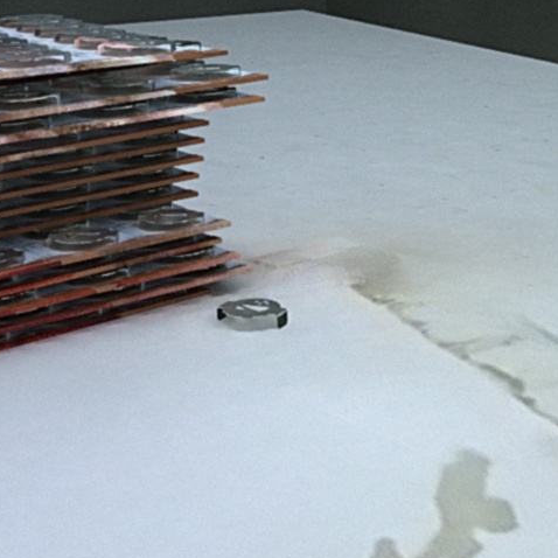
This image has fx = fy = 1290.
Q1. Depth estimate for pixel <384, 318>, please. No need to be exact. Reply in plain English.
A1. Around 38 cm.

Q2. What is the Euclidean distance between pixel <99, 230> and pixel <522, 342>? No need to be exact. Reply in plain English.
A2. I'd say 13 cm.

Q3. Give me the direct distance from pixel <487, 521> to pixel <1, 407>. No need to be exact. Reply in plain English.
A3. About 13 cm apart.

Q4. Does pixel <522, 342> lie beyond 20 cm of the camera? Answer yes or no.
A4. yes

